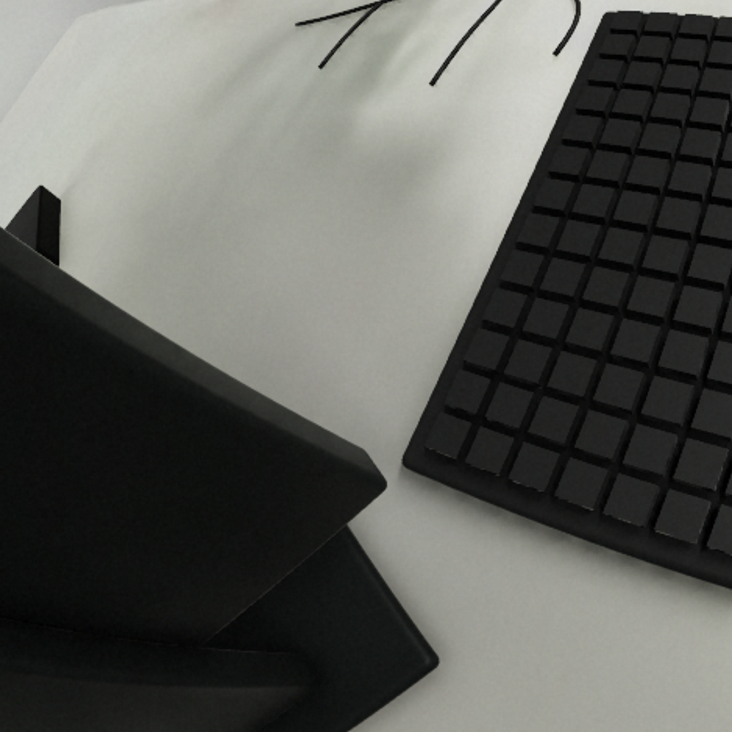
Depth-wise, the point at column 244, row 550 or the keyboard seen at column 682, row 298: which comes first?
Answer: The point at column 244, row 550
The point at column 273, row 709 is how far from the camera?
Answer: About 25.4 centimetres
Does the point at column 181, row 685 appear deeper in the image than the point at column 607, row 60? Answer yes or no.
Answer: No
